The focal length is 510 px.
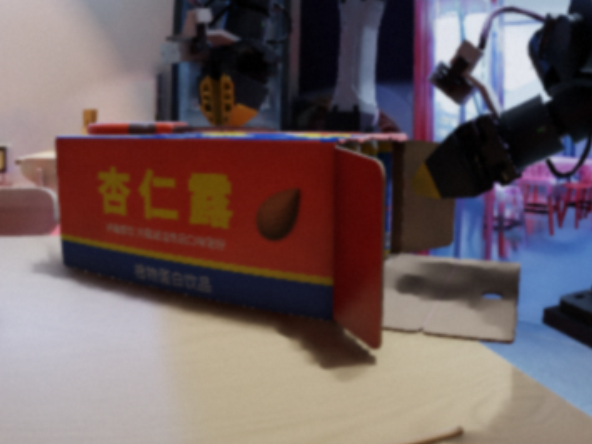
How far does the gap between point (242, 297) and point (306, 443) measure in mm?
195

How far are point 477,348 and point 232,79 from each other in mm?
382

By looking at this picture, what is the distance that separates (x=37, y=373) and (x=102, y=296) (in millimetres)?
149

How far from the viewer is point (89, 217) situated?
48.2 cm

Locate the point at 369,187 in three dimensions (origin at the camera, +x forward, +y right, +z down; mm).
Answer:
(309, 45, -21)

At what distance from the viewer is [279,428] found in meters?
0.244

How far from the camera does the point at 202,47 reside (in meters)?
0.498

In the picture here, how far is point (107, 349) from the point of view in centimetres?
32.7

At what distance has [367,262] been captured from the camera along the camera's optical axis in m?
0.319

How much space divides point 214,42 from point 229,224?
10.16 inches

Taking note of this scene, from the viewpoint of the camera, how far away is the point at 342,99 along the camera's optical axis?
78.0 centimetres

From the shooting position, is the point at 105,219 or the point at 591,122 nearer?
the point at 591,122

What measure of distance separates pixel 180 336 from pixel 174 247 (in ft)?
0.340

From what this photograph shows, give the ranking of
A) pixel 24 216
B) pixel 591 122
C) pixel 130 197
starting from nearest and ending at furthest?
pixel 591 122 < pixel 130 197 < pixel 24 216

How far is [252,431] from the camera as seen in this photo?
0.789 ft

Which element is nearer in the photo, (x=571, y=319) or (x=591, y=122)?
(x=571, y=319)

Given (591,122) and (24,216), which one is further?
(24,216)

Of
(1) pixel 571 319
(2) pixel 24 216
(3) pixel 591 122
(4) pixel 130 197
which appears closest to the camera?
(1) pixel 571 319

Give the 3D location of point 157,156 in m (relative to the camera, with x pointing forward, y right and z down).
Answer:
(0.428, -0.121, -0.055)

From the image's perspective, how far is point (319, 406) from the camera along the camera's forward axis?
26.4 centimetres

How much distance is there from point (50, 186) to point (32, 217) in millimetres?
1068

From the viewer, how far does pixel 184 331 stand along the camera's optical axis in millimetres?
364

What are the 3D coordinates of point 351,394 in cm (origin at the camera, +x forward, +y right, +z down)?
(27.5, 2.9, 9.8)
